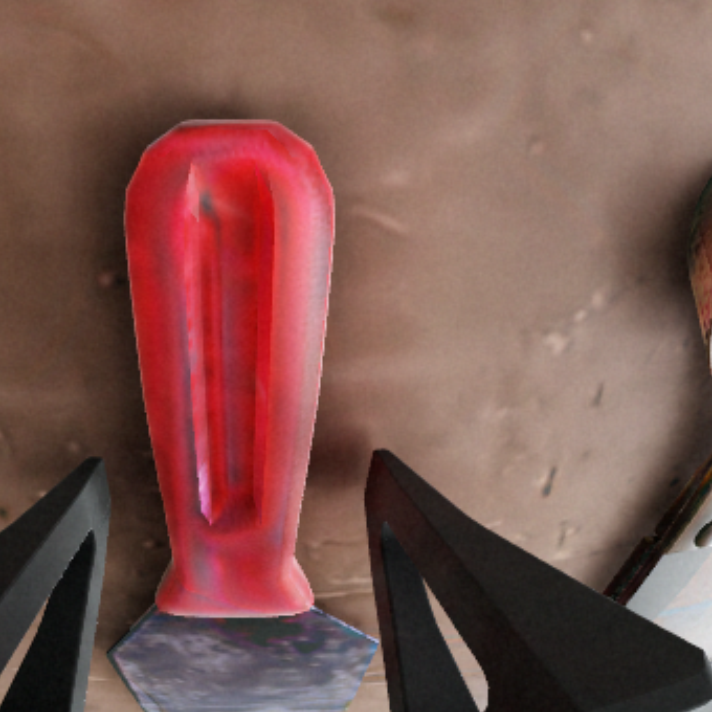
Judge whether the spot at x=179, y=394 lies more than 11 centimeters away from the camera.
No.
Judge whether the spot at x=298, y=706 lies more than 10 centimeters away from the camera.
Yes.
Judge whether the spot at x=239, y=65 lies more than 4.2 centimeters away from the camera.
Yes.
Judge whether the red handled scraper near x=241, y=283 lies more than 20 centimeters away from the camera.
No.
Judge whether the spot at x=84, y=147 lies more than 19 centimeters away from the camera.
No.
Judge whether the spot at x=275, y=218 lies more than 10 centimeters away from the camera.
No.
